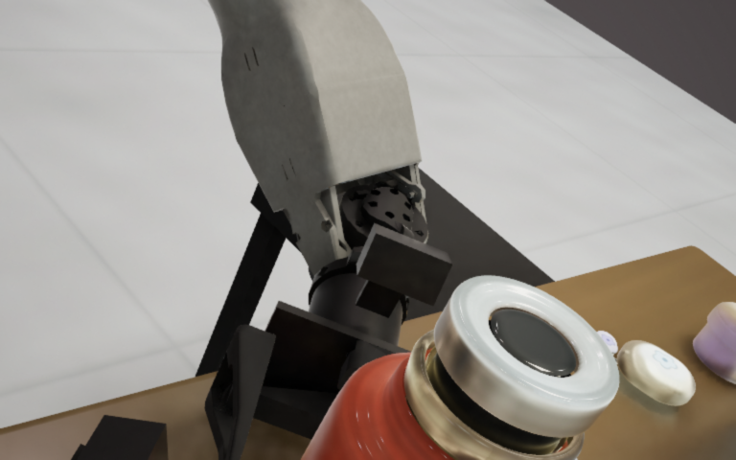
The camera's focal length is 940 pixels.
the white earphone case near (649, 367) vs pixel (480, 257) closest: The white earphone case near (649, 367).
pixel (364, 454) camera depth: 254 mm.
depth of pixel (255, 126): 613 mm.
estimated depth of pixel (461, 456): 246 mm.
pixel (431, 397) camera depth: 249 mm.
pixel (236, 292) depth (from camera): 1036 mm.
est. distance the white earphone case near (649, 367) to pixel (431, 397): 543 mm.
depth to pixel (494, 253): 1051 mm.
